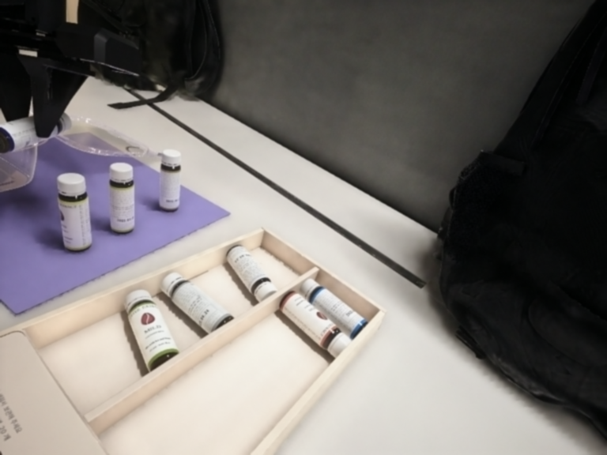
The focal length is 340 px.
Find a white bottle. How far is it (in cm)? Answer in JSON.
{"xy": [301, 315], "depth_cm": 32.3}
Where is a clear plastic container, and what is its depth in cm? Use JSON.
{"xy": [99, 144], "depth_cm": 51.6}
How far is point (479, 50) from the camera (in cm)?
49.3
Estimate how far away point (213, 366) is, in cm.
28.0
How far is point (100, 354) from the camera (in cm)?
26.5
